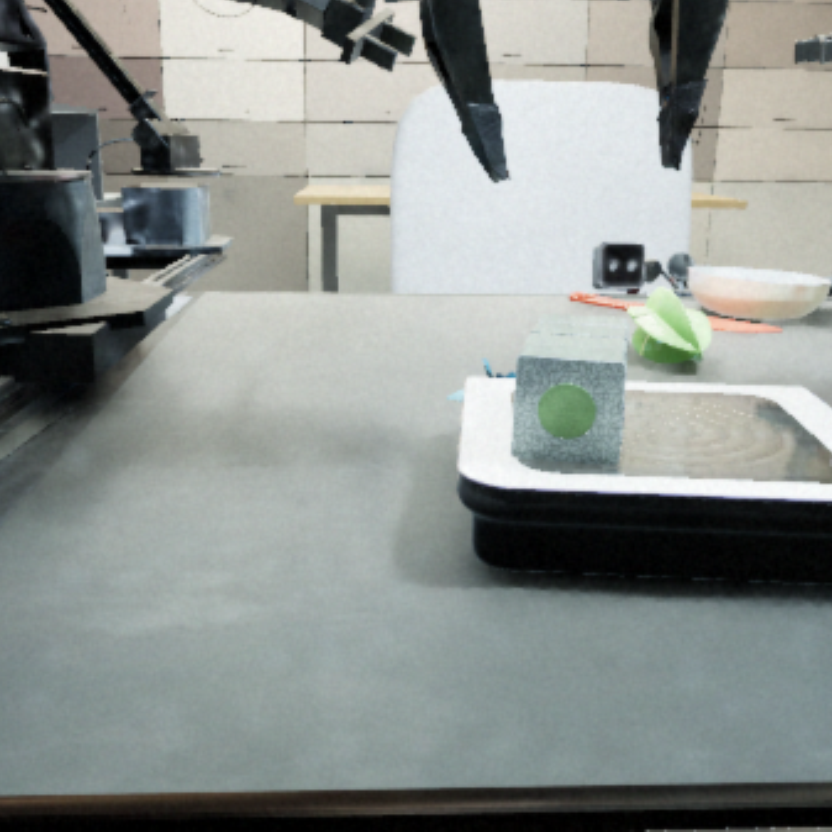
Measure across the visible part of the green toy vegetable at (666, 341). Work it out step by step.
Physical size ≈ 4.6 cm
Endpoints: (648, 360), (697, 311)
Apparent size = √((697 - 648)² + (360 - 311)²) = 69 px
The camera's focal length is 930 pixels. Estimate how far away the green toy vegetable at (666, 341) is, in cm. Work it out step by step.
Depth = focal length · physical size / apparent size = 930 · 4.6 / 69 = 62.0 cm
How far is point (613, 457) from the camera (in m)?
0.316
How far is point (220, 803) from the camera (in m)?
0.176
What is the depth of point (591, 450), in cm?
31.7
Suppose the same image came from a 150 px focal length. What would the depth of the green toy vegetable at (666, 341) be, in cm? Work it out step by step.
Depth = focal length · physical size / apparent size = 150 · 4.6 / 69 = 10.0 cm
